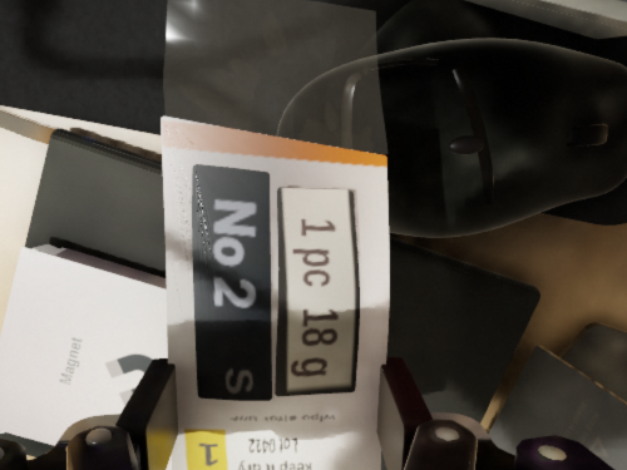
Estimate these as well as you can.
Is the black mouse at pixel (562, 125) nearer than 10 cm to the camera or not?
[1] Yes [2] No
2

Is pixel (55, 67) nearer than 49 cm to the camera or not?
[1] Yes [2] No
1

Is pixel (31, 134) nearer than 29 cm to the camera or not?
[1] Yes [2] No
1

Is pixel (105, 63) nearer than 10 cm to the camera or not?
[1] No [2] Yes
1

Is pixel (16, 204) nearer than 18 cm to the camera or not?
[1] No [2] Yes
1

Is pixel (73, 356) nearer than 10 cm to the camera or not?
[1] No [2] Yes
1

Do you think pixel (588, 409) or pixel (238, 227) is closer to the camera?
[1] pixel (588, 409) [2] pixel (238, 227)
2

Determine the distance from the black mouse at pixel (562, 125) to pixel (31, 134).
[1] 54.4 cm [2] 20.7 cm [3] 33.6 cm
2

